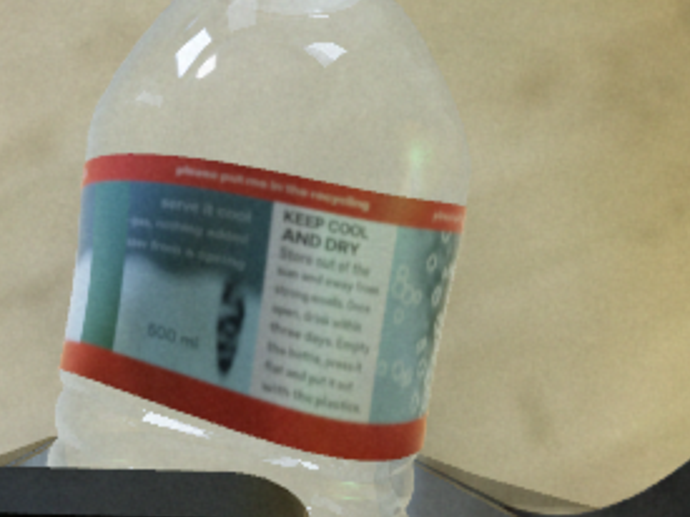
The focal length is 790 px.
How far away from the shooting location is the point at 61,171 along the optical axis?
19.3 centimetres

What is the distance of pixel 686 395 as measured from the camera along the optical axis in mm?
220

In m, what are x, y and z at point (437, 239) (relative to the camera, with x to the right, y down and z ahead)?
(0.014, -0.003, 0.133)

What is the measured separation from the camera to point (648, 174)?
0.723 ft

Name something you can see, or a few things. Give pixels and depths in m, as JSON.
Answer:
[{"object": "plastic bottle", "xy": [254, 299], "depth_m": 0.118}]

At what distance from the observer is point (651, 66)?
0.22 m

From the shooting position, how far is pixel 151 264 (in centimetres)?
12.0

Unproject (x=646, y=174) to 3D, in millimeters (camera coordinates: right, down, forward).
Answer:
(74, -22, 220)

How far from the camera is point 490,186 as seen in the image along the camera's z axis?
0.21 meters

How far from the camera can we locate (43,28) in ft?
0.64

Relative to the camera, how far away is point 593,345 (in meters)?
0.22
